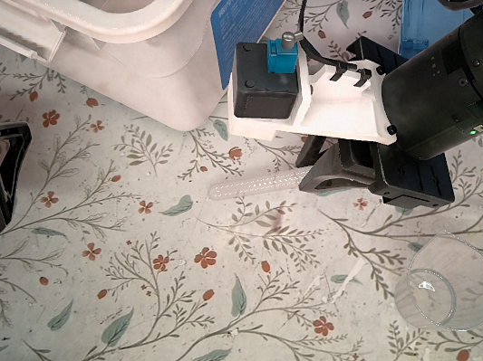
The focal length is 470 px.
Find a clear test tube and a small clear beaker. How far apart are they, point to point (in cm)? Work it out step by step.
Clear test tube: pixel (291, 180), depth ~ 35.1 cm
Small clear beaker: pixel (434, 277), depth ~ 35.8 cm
Difference in the image plane ~ 13.3 cm
Depth difference = 35.8 - 35.1 = 0.7 cm
Total distance = sqrt(difference in the image plane**2 + depth difference**2) = sqrt(13.3**2 + 0.7**2) = 13.3 cm
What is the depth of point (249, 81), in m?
0.223
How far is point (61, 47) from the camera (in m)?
0.356
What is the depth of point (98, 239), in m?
0.381
